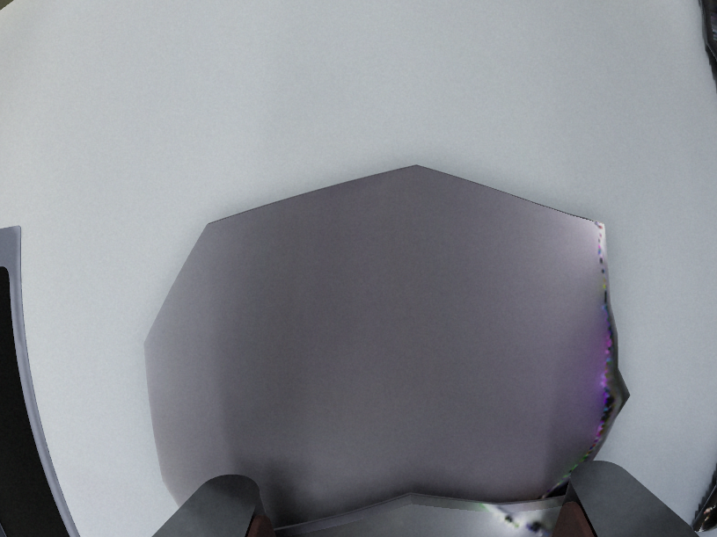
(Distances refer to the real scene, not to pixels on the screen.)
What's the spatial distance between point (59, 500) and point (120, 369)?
My estimate is 12.8 cm.

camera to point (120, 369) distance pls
14.8 cm, roughly.

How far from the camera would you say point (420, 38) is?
Point (420, 38) sits about 13.6 cm away.

